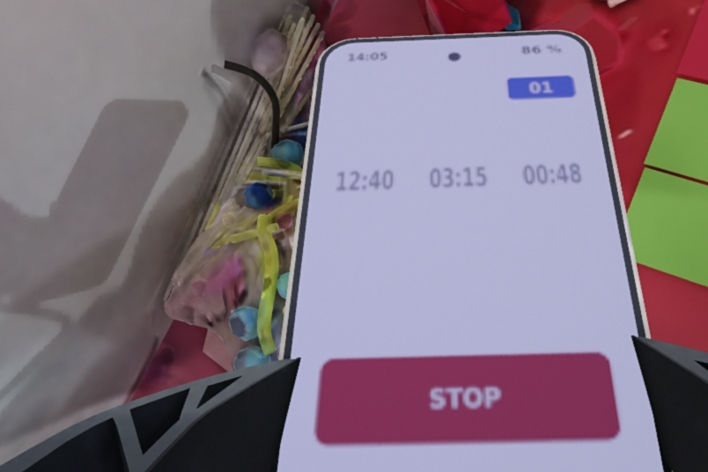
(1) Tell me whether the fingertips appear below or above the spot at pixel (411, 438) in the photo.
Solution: above
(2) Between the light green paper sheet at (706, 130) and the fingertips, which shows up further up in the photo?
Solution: the light green paper sheet at (706, 130)
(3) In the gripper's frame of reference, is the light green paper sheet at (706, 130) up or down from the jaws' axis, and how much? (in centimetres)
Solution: up 3.0 cm
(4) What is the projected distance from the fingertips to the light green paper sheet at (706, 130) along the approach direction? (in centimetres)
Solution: approx. 35.6 cm
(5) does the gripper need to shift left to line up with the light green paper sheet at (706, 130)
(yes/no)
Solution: no
